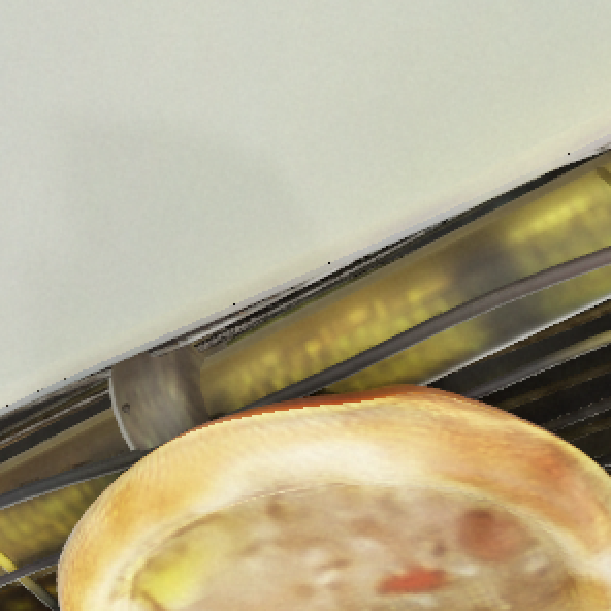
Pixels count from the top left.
- What depth does the camera see the surface at (543, 457) at?
- 15.4 cm.
- which one closer to camera, the surface at (397, 263) or the surface at (397, 46)?
- The surface at (397, 46).
- Find the distance between the surface at (568, 529) and the camera.
- 15.6 cm.
